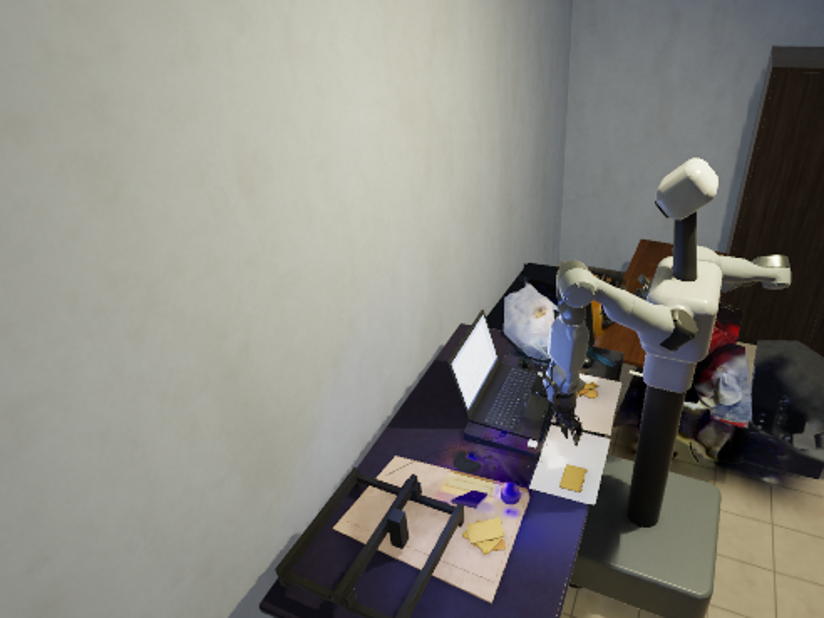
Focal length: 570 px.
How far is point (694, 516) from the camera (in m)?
2.334
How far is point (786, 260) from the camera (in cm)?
200.5
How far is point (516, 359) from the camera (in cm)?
238.0
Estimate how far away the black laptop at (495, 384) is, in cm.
200.9
